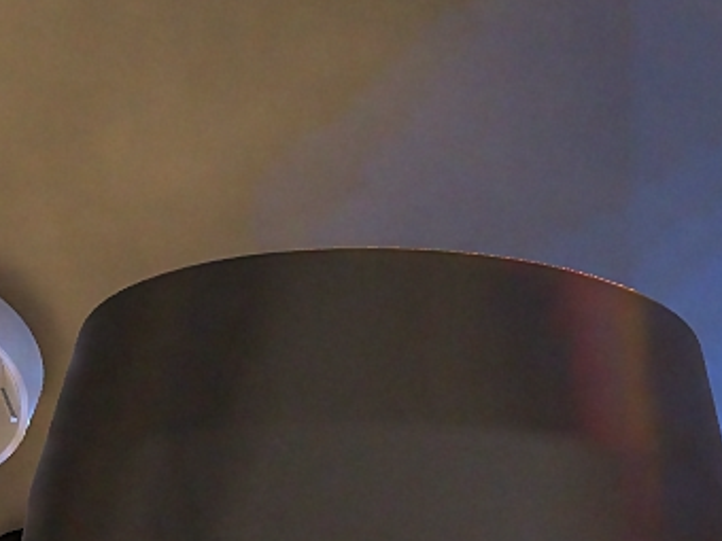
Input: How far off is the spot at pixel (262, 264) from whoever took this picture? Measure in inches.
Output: 4.1 in
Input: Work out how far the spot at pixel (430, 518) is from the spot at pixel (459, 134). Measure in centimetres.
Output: 17.9 cm
